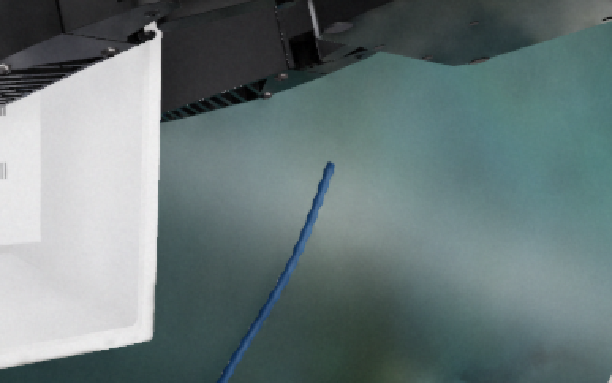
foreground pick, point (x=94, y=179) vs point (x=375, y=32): point (x=375, y=32)
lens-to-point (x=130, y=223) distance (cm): 21.9
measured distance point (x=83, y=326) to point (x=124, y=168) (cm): 4.0
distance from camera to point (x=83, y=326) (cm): 21.5
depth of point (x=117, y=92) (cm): 22.0
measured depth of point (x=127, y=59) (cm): 21.6
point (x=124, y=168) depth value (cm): 22.0
